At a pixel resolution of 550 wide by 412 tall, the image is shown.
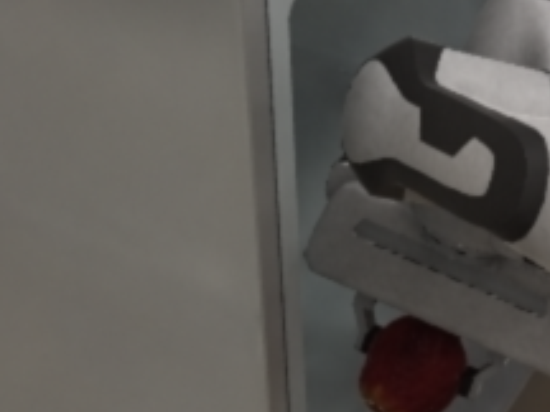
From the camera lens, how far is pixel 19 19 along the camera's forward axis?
1149mm

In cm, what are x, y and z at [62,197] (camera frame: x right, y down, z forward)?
(-13.3, -0.6, 123.6)

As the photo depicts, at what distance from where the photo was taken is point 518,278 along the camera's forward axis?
130.4 cm

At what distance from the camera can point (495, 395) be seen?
59.15 inches

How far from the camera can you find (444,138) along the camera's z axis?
107.4cm

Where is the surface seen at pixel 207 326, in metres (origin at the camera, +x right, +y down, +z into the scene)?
(-0.042, 0.076, 1.241)

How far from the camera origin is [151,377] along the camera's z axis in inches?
51.55

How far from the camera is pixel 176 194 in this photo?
117.4cm

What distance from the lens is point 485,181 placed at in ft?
3.37

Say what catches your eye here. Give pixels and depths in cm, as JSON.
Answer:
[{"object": "dark red fruit", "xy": [413, 387], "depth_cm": 134.2}]

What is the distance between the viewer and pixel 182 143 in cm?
114.2
